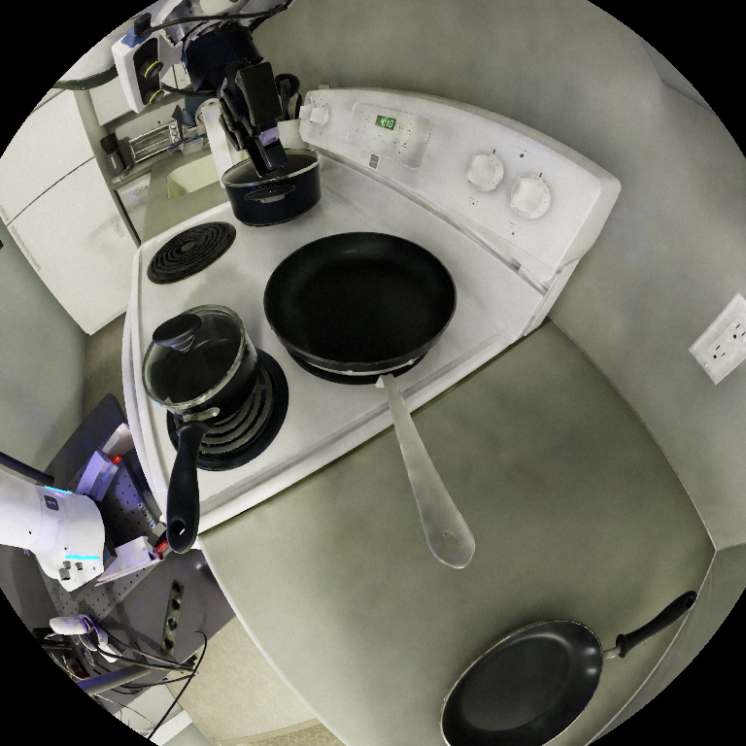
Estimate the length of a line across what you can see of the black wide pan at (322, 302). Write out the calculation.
Actual span ~ 26.9 cm
Edge pixels: (263, 304), (456, 304)
Span in the image = 456 - 263 = 193 px
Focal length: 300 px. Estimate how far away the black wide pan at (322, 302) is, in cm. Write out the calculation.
Distance = focal length * actual span / span in the image = 300 * 26.9 / 193 = 41.8 cm
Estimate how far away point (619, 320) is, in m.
0.33
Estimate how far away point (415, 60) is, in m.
0.33
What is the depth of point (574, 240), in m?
0.26
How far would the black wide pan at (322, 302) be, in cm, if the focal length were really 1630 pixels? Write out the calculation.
Distance = focal length * actual span / span in the image = 1630 * 26.9 / 193 = 227.2 cm
